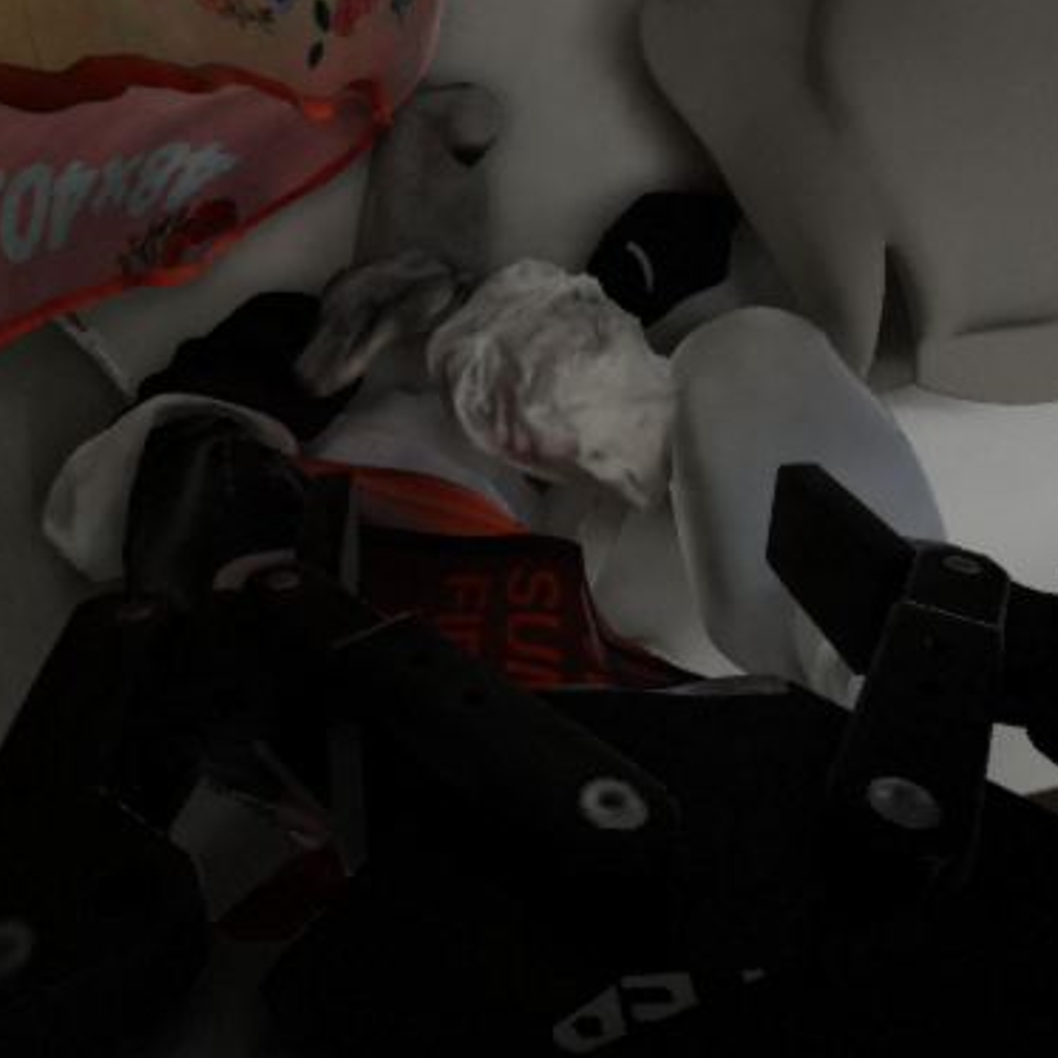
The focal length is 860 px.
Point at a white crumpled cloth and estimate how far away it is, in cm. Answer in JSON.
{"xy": [608, 407], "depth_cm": 39.8}
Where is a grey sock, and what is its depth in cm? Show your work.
Position in the image: (432, 143)
Edge pixels: (368, 165), (487, 185)
Size in pixels = sqrt((487 - 368)^2 + (185 - 165)^2) = 121 px
Physical size ≈ 7.4 cm
Depth = focal length * physical size / size in pixels = 860 * 7.4 / 121 = 52.6 cm
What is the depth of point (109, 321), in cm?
59.5
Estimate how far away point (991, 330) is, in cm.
46.1
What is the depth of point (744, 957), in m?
0.068
